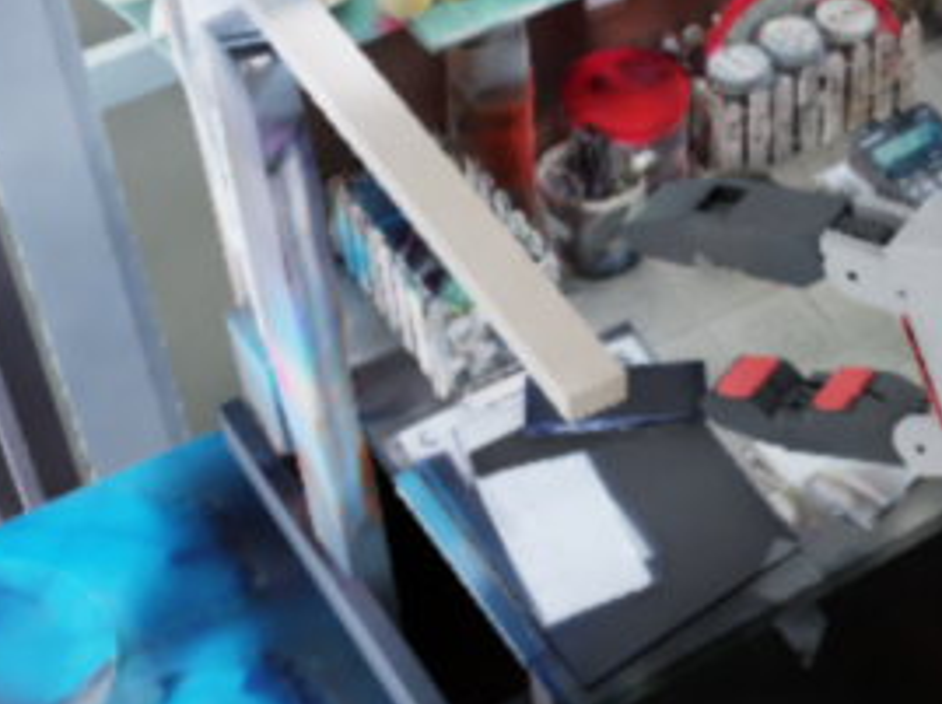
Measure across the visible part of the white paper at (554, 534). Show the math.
Actual size ≈ 9.8 cm
Edges: (509, 556), (615, 507)
Size in pixels = √((615 − 509)² + (556 − 507)²) = 117 px
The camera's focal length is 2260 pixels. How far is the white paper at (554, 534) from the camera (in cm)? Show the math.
Distance = focal length × actual size / size in pixels = 2260 × 9.8 / 117 = 189.3 cm
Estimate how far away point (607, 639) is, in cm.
178.6
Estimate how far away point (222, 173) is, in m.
1.942
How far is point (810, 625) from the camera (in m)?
1.853
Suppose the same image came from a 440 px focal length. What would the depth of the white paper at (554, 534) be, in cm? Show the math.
Distance = focal length × actual size / size in pixels = 440 × 9.8 / 117 = 36.9 cm
